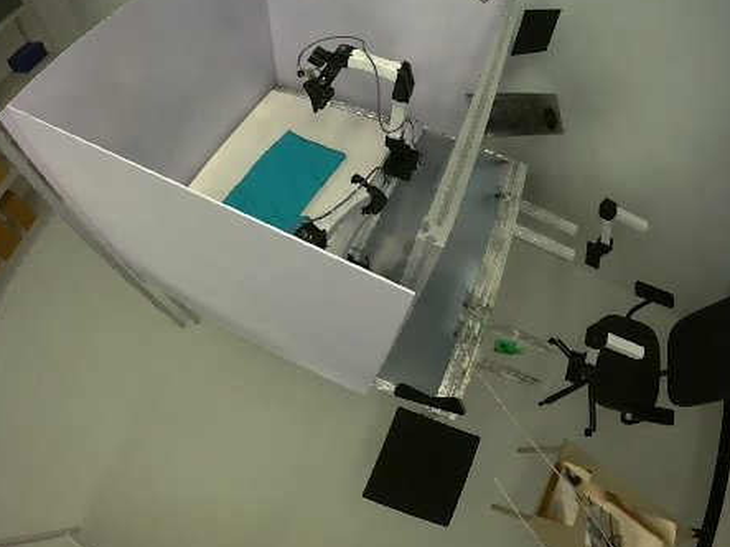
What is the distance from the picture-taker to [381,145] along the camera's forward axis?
64.64 inches

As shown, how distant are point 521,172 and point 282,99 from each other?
120.7 cm

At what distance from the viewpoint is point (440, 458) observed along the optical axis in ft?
3.667

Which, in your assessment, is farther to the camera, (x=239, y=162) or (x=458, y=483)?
(x=239, y=162)

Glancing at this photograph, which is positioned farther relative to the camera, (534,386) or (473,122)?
(534,386)

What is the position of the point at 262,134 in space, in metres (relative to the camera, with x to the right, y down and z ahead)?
(-0.466, -0.639, 1.640)

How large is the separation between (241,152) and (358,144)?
52.3 cm

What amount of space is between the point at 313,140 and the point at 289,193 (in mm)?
313

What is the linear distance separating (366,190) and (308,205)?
1.683 ft

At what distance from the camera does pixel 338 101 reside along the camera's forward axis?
5.844ft

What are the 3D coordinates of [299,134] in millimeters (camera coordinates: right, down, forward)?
(-296, -632, 1648)

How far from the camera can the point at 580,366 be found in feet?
3.849

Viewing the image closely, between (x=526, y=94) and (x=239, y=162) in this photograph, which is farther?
(x=239, y=162)

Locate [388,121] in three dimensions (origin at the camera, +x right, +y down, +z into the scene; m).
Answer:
(0.114, -0.725, 1.732)

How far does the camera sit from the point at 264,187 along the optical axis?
59.33 inches

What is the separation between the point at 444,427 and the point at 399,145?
1.065m

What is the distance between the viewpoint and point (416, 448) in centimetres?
112.9

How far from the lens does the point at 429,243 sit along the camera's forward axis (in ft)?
1.310

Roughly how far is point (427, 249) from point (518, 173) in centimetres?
143.9

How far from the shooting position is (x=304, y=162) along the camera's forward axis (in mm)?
1569

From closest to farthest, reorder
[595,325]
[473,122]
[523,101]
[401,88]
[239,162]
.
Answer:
[473,122], [595,325], [401,88], [523,101], [239,162]

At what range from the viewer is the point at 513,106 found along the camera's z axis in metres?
1.324

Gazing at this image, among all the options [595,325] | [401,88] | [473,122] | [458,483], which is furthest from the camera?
[401,88]
